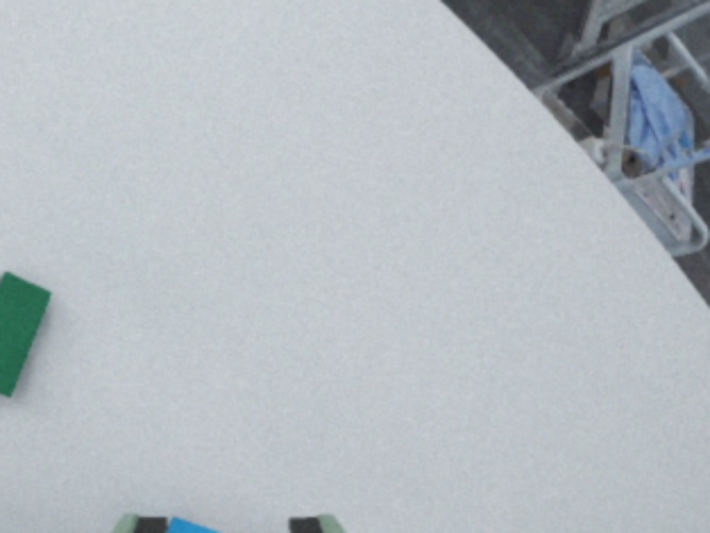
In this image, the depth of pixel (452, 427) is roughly 370mm.
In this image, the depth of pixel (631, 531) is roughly 457mm.
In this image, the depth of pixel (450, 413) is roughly 371mm.
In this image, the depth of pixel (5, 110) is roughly 261mm.
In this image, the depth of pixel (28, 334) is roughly 245mm.
